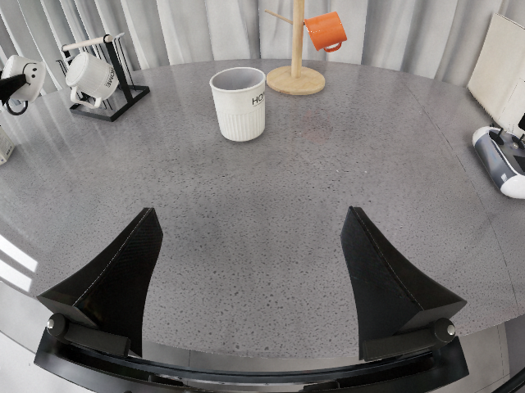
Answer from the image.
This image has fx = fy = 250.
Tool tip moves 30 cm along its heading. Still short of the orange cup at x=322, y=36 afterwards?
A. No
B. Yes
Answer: B
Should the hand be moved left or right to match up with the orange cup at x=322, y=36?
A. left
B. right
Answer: B
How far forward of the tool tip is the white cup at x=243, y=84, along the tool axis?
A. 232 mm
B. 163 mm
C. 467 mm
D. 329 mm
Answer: D
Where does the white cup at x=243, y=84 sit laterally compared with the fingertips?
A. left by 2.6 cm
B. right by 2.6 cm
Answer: A
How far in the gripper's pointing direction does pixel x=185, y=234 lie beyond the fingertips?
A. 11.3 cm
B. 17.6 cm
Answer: A
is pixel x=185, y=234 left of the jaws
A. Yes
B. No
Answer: A
